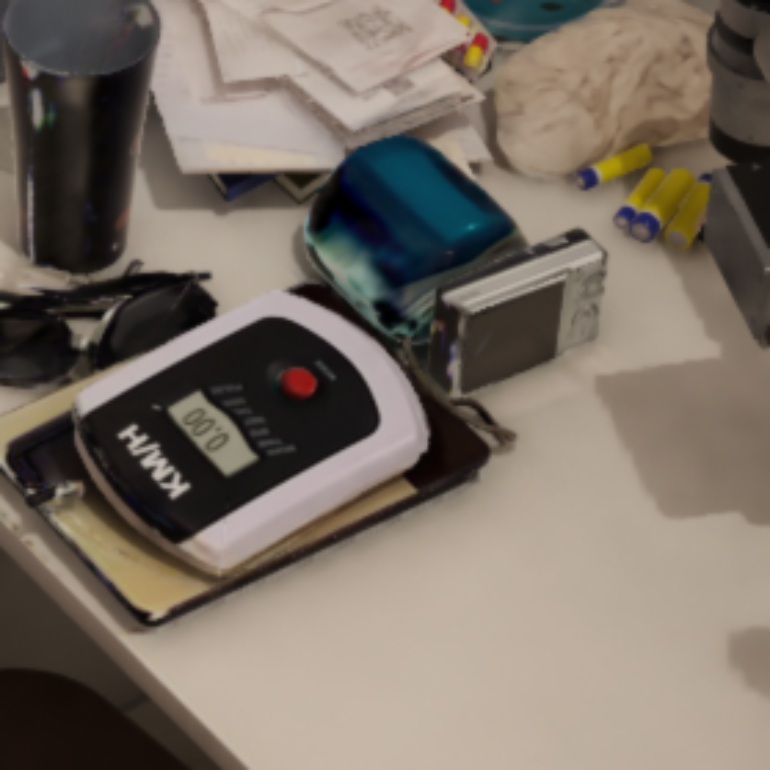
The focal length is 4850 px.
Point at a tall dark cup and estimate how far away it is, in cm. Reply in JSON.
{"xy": [81, 169], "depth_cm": 234.9}
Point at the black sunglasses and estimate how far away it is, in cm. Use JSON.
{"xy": [26, 357], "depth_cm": 234.2}
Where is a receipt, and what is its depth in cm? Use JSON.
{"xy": [371, 1], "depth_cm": 246.8}
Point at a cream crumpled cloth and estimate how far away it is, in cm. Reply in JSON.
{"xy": [641, 48], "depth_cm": 249.2}
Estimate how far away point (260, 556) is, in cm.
222.6
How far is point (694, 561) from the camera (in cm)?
226.7
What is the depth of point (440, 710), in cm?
219.4
